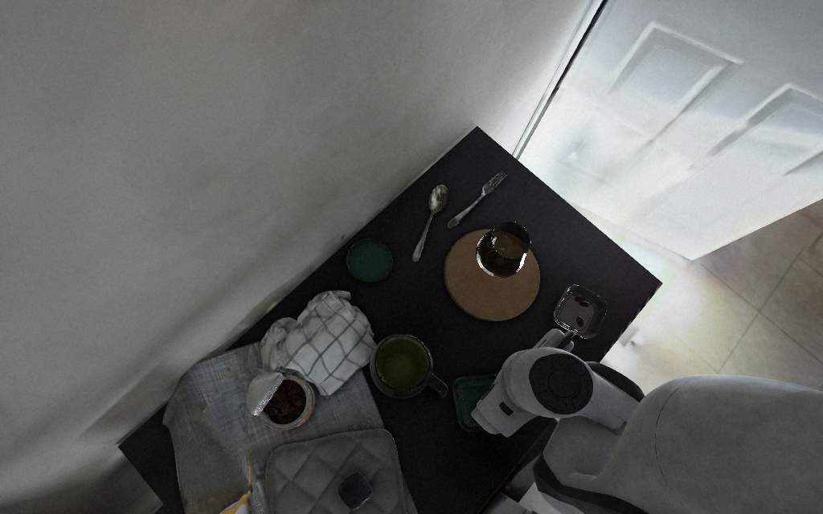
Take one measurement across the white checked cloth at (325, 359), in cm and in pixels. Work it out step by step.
Physical size ≈ 14.1 cm
Endpoints: (297, 318), (343, 385)
Size in pixels = √((343 - 297)² + (385 - 318)²) = 81 px
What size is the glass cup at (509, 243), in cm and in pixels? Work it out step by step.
Physical size ≈ 10.7 cm
Endpoints: (483, 270), (525, 228)
Size in pixels = √((525 - 483)² + (270 - 228)²) = 59 px
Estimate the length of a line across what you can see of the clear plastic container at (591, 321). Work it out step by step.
Physical size ≈ 8.5 cm
Endpoints: (559, 300), (602, 321)
Size in pixels = √((602 - 559)² + (321 - 300)²) = 48 px
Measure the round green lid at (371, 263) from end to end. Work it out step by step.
Physical size ≈ 9.0 cm
Endpoints: (353, 244), (385, 277)
Size in pixels = √((385 - 353)² + (277 - 244)²) = 46 px
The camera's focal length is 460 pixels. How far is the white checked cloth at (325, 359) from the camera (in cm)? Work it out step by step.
Depth = focal length × physical size / size in pixels = 460 × 14.1 / 81 = 80.1 cm
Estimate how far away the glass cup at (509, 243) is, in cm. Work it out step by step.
Depth = focal length × physical size / size in pixels = 460 × 10.7 / 59 = 83.4 cm
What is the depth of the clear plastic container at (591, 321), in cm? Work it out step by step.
Depth = focal length × physical size / size in pixels = 460 × 8.5 / 48 = 81.5 cm
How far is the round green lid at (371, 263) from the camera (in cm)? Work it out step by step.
Depth = focal length × physical size / size in pixels = 460 × 9.0 / 46 = 90.0 cm
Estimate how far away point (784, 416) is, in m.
0.261
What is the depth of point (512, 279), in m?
0.882
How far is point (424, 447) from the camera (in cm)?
78.6
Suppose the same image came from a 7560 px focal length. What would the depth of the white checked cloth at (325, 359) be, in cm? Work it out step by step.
Depth = focal length × physical size / size in pixels = 7560 × 14.1 / 81 = 1316.0 cm
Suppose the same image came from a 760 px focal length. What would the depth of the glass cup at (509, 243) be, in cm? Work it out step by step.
Depth = focal length × physical size / size in pixels = 760 × 10.7 / 59 = 137.8 cm
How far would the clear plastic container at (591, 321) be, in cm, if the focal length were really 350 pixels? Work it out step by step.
Depth = focal length × physical size / size in pixels = 350 × 8.5 / 48 = 62.0 cm
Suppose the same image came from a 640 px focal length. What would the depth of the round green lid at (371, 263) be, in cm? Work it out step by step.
Depth = focal length × physical size / size in pixels = 640 × 9.0 / 46 = 125.2 cm
